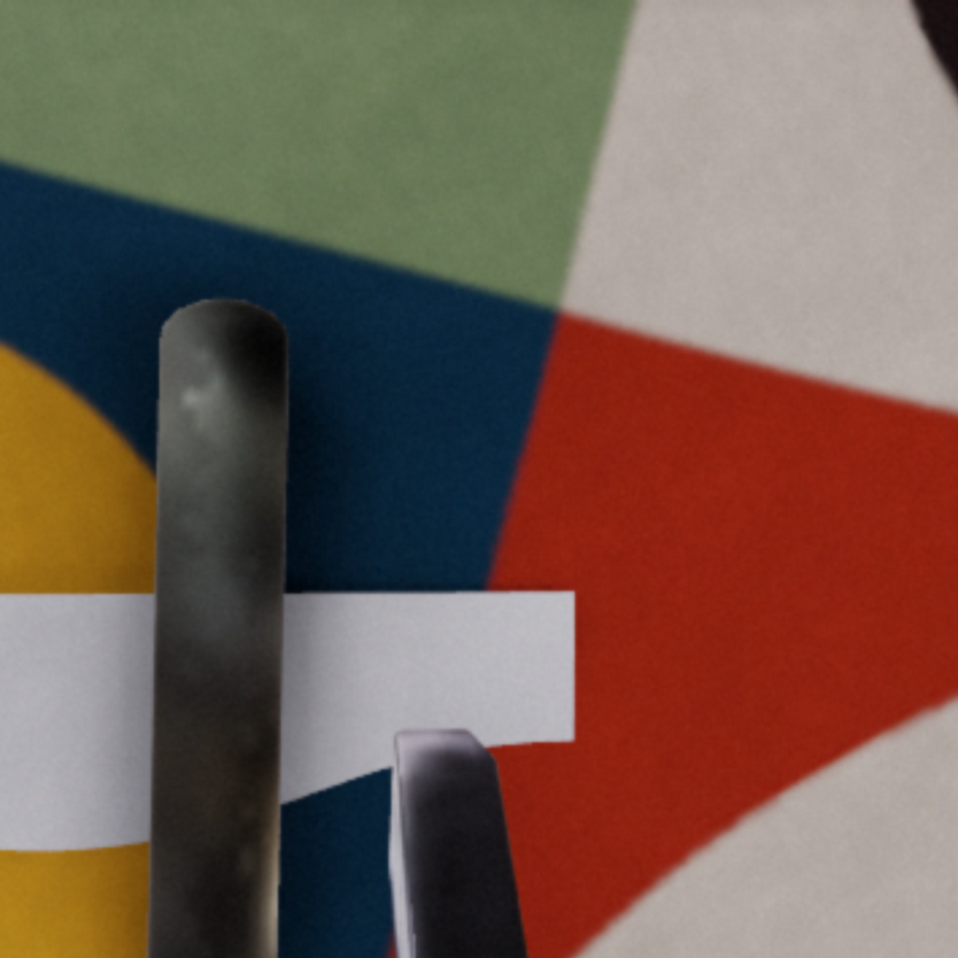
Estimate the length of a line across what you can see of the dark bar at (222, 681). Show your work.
Actual span ≈ 1.5 cm
Edge pixels: (154, 680), (283, 682)
Span in the image = √((283 − 154)² + (682 − 680)²) = 129 px
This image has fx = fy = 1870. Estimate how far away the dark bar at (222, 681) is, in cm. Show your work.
Depth = focal length × actual span / span in the image = 1870 × 1.5 / 129 = 21.7 cm
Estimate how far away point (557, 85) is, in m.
0.235
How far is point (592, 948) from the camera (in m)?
0.235
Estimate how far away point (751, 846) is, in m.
0.234
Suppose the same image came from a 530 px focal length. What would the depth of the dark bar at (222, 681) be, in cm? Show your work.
Depth = focal length × actual span / span in the image = 530 × 1.5 / 129 = 6.2 cm
